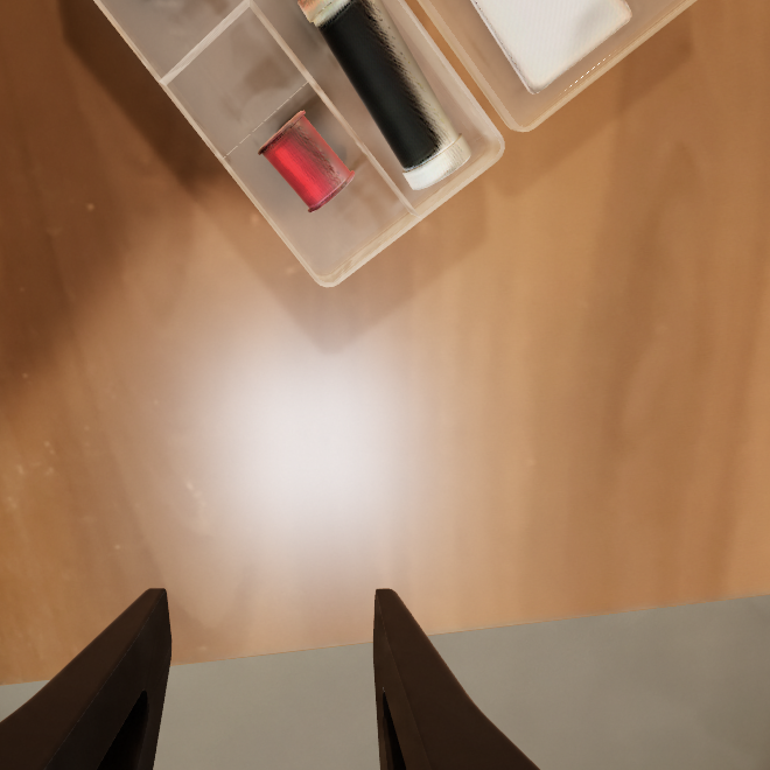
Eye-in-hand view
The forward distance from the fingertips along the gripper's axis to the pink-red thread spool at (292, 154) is 10 cm.
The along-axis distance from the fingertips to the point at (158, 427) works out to 11 cm.
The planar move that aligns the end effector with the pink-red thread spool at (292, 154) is 0 cm to the right and 7 cm up.
